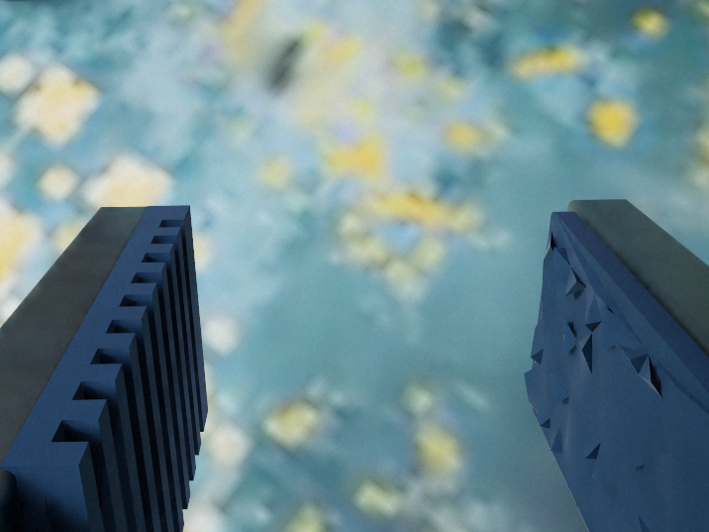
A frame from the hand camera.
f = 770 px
depth from camera for the point at (169, 332)
Reply in plain English. The z-distance from the camera to the point at (169, 332) is 6.3 centimeters.
What distance separates the point at (45, 135) from the camera? Reply in plain English. In camera coordinates, the point at (45, 135) has a depth of 17.9 centimeters.
I'm checking: the point at (159, 7) further than 10 centimeters from the camera? Answer yes or no. Yes.
Report the depth value at the point at (227, 21). Reply in plain English. The point at (227, 21) lies at roughly 18.5 centimeters from the camera.
Does the point at (168, 202) fall at a range of less than 29 centimeters from the camera? Answer yes or no. Yes.
Taking the point at (130, 237) as the closer one, how much farther is the point at (136, 203)? Reply in plain English. In this image, the point at (136, 203) is behind the point at (130, 237) by roughly 10.5 centimeters.
What is the true 3D distance from the point at (45, 135) to the point at (130, 237)? Reply in plain English. Taking depth into account, the point at (45, 135) and the point at (130, 237) are 12.7 centimeters apart.
